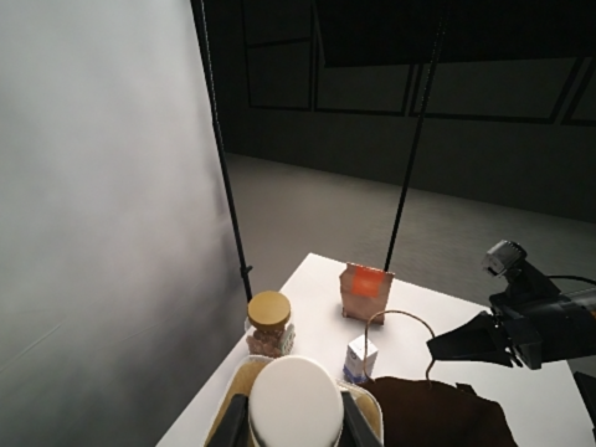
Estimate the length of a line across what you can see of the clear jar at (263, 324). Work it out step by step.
Actual size ≈ 10.8 cm
Edge pixels: (244, 326), (294, 323)
Size in pixels = √((294 − 244)² + (326 − 323)²) = 50 px
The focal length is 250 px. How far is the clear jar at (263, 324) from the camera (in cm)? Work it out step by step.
Distance = focal length × actual size ÷ size in pixels = 250 × 10.8 ÷ 50 = 54.0 cm
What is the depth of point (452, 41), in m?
0.997
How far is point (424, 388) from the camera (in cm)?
31.3
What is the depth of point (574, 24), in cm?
84.6
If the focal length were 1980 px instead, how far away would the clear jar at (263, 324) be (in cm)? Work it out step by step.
Distance = focal length × actual size ÷ size in pixels = 1980 × 10.8 ÷ 50 = 427.7 cm
